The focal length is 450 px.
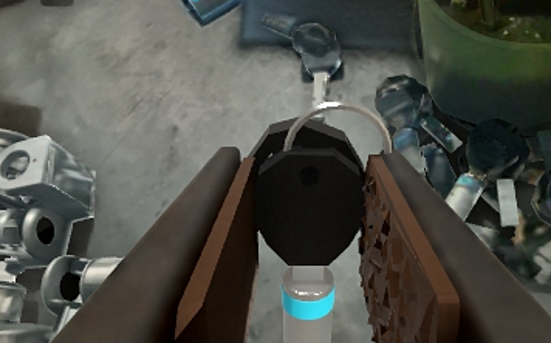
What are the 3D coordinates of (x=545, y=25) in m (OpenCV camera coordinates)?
(0.120, -0.065, 0.195)

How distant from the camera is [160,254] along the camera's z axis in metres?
0.04

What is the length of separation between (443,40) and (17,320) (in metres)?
0.22

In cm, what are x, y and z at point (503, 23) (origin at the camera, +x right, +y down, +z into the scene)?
(10.4, -6.7, 20.1)

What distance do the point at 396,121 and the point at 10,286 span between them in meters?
0.19

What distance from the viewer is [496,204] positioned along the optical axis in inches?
6.99

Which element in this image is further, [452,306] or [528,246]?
[528,246]

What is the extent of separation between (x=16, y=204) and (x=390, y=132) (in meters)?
0.19

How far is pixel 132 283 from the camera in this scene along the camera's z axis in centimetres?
4.0

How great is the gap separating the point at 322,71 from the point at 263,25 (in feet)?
0.18

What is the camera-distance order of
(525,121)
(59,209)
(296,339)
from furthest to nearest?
1. (59,209)
2. (525,121)
3. (296,339)

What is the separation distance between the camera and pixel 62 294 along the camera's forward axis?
0.670 feet

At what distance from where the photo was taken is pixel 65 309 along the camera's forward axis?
189 millimetres

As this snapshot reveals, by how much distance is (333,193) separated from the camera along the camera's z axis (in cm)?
8.0

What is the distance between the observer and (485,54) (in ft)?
0.52

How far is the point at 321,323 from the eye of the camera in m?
0.09

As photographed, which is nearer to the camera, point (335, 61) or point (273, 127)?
point (273, 127)

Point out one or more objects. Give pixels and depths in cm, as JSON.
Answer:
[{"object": "keys", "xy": [327, 51], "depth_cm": 24.8}]
